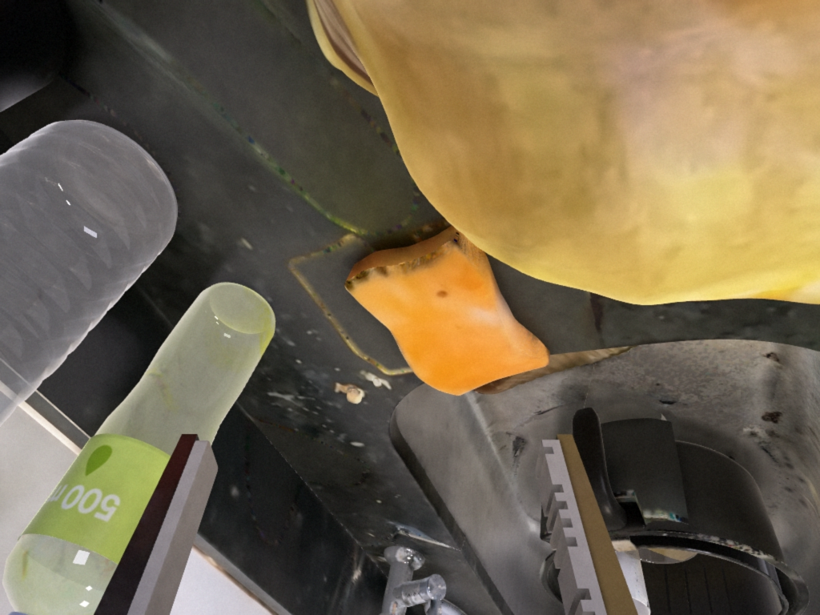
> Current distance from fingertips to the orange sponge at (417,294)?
Right now, the orange sponge is 182 millimetres from the gripper tips.
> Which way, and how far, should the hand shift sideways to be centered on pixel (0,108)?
I need to move sideways to line up with pixel (0,108), and the move is 187 millimetres to the left.
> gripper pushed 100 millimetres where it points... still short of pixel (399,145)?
No.
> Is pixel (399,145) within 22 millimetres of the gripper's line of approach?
No.
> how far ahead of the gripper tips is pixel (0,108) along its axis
Looking down the gripper's axis, the fingertips are behind pixel (0,108) by 182 millimetres.
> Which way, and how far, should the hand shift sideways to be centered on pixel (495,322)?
For the fingers to line up with pixel (495,322), the hand should shift 57 millimetres to the right.
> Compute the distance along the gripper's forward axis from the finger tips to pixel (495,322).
Projected onto the approach axis, the distance from the fingertips to pixel (495,322) comes to 164 millimetres.
